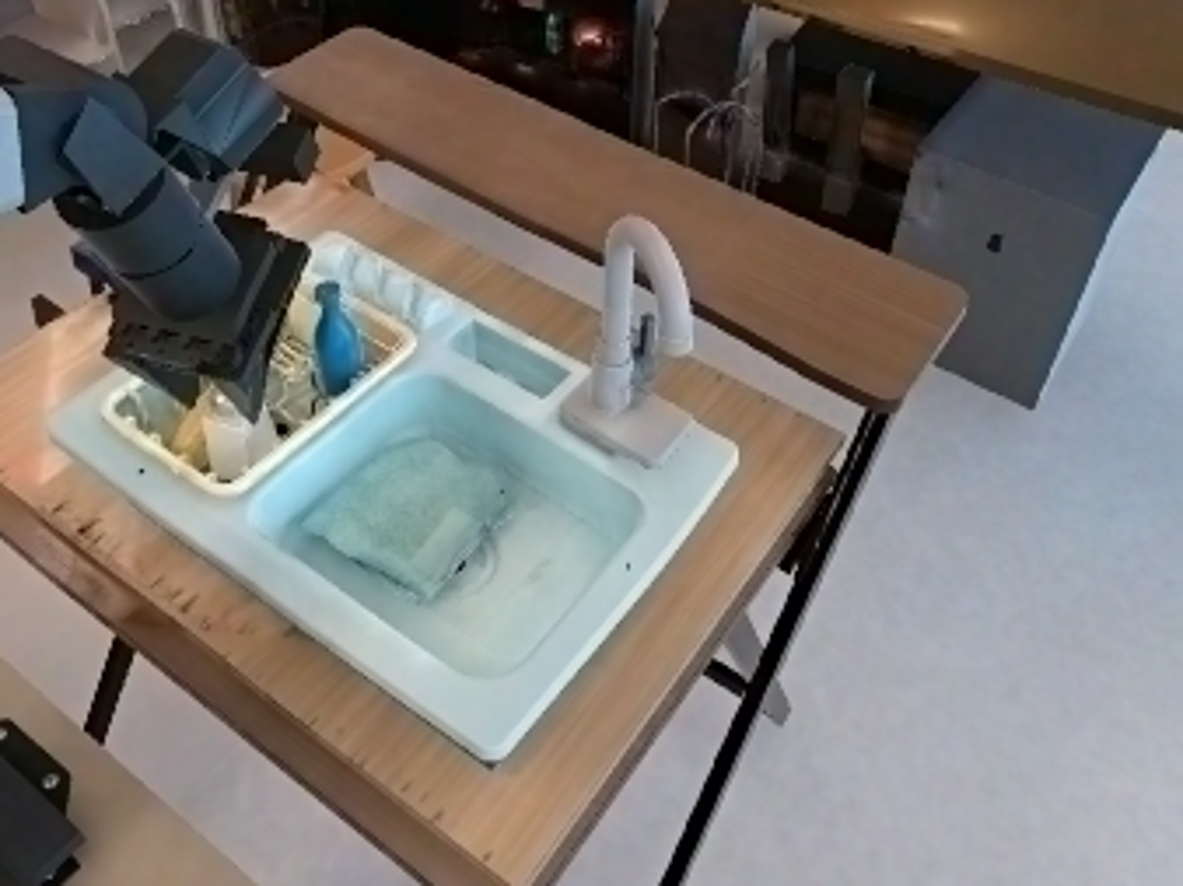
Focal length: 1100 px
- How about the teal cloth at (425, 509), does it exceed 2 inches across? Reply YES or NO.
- YES.
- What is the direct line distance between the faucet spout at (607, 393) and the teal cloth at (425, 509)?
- Approximately 5.8 inches.
